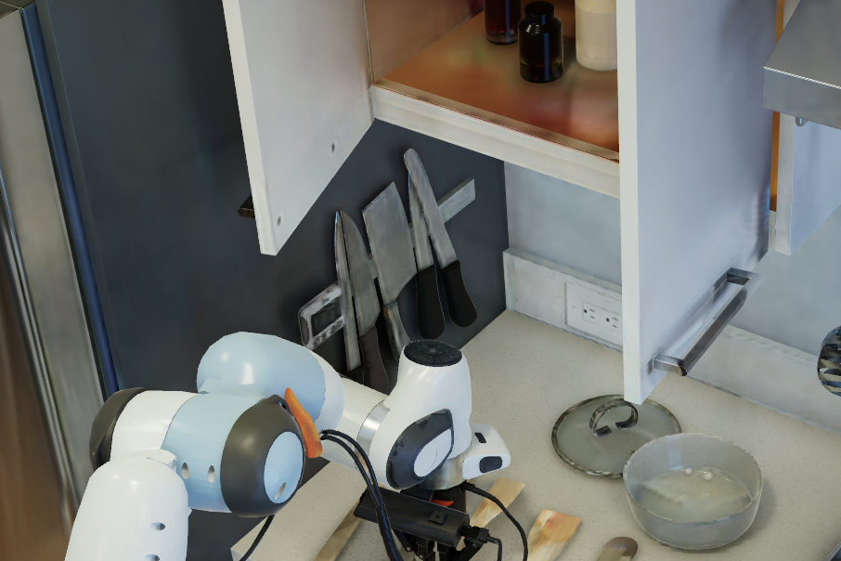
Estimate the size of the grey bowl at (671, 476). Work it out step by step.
Actual size: about 17.5 cm
Edge pixels: (625, 490), (762, 490)
Size in pixels = 762 - 625 = 137 px
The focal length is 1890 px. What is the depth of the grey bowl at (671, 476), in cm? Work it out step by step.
Depth = focal length * actual size / size in pixels = 1890 * 17.5 / 137 = 241.4 cm
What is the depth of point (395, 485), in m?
2.14
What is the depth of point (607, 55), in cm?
231.0
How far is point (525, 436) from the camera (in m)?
2.64
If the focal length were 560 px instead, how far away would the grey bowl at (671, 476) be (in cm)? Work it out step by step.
Depth = focal length * actual size / size in pixels = 560 * 17.5 / 137 = 71.5 cm
